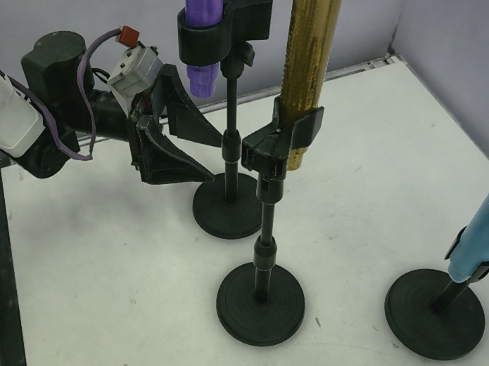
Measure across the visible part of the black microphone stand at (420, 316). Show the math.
True size ~ 11.6 cm
Endpoints: (386, 320), (483, 309)
Size in the image = sqrt((483 - 386)**2 + (320 - 309)**2) = 98 px
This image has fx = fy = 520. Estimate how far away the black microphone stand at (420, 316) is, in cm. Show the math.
Depth = focal length * true size / size in the image = 520 * 11.6 / 98 = 61.6 cm
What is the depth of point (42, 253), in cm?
70.0
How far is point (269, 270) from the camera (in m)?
0.565
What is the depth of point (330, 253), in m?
0.690
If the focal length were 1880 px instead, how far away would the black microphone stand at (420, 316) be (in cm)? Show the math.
Depth = focal length * true size / size in the image = 1880 * 11.6 / 98 = 222.5 cm
